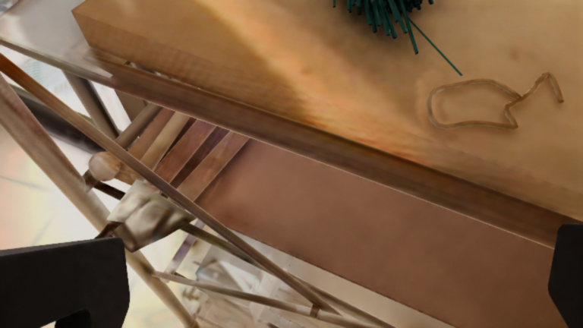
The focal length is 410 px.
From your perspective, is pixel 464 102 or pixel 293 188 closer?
pixel 464 102

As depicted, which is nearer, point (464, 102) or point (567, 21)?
point (464, 102)

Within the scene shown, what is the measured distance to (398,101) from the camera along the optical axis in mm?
134

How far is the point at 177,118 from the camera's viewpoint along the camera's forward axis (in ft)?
1.58

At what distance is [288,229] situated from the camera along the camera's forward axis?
16.62 inches

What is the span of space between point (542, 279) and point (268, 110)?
0.37m

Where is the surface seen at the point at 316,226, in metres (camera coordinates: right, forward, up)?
(0.025, 0.424, -0.064)

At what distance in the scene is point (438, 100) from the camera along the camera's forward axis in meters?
0.13

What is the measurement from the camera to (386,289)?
38.9 cm

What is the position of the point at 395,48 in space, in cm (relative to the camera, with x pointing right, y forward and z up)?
(3.8, 14.8, 4.1)

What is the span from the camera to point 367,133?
136 millimetres

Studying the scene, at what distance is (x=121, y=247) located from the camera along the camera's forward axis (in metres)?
0.07

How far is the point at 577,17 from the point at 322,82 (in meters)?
0.10

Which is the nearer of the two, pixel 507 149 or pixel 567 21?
pixel 507 149

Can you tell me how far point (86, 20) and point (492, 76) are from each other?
0.15 m

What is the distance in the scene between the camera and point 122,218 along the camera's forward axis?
1.320 ft

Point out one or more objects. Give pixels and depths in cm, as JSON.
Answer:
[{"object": "thin brown strand", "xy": [555, 86], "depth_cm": 13.6}, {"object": "round brown knob", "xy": [105, 167], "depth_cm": 45.3}]

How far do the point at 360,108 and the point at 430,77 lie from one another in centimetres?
2.9
